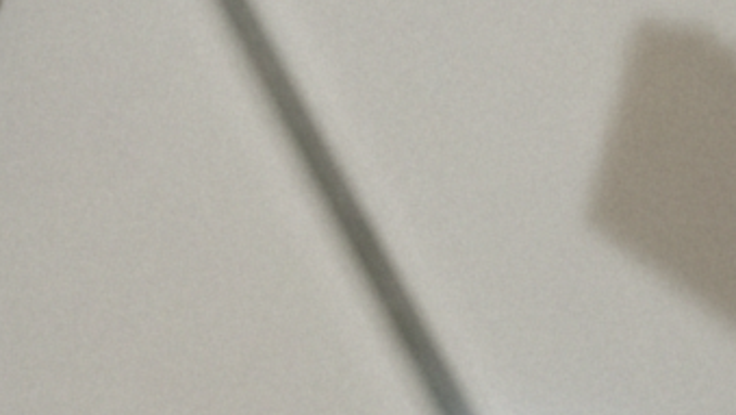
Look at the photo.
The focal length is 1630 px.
Q1. How far does pixel (172, 111) sit from pixel (376, 214) (inches)? Tell me briefly.
A1. The distance is about 1.2in.

Q2. i need the depth for pixel (172, 111)
Answer in inches. Tell me briefly.
A2. About 8.2in from the camera.

Q3. Depth to pixel (602, 198), please. Answer in inches. Tell me briefly.
A3. 7.5in.

